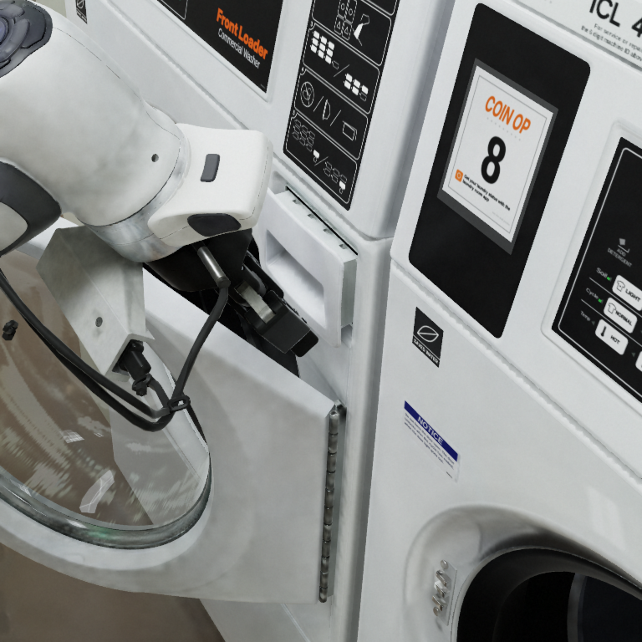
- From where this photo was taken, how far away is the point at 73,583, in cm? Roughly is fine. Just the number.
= 167
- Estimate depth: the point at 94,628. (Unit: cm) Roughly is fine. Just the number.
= 161
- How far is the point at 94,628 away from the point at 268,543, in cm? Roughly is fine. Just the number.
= 65
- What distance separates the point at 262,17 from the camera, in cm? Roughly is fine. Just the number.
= 92
